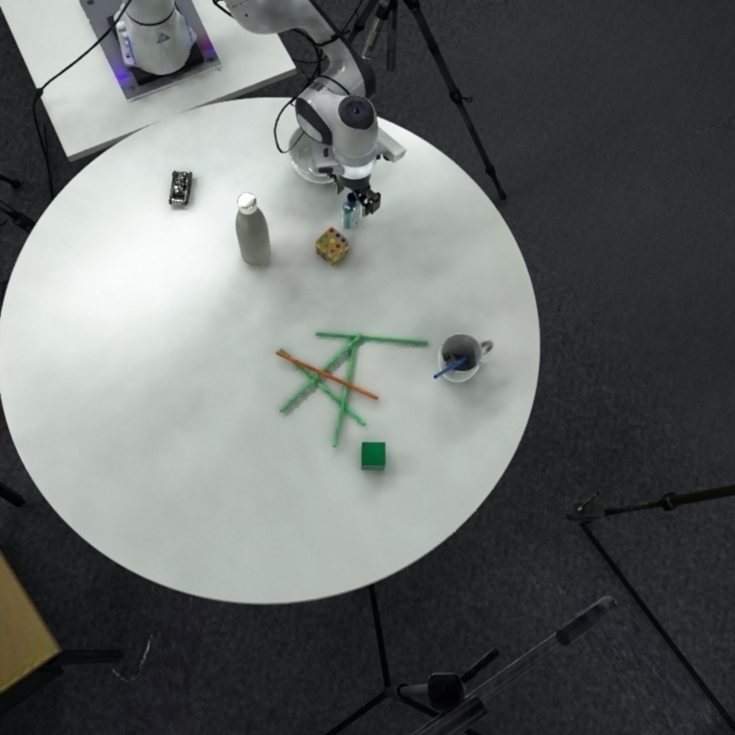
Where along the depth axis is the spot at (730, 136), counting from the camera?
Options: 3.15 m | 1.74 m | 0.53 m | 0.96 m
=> 3.15 m
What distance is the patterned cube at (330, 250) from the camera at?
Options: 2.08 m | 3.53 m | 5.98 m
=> 2.08 m
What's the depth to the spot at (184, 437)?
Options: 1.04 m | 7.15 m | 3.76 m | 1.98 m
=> 1.98 m
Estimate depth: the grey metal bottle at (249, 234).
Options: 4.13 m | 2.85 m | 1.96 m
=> 1.96 m
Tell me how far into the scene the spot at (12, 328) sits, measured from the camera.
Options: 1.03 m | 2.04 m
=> 2.04 m
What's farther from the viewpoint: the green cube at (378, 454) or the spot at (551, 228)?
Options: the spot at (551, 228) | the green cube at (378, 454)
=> the spot at (551, 228)
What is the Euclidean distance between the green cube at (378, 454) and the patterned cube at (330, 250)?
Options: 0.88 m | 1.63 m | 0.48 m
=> 0.48 m
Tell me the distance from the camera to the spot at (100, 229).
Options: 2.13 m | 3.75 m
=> 2.13 m
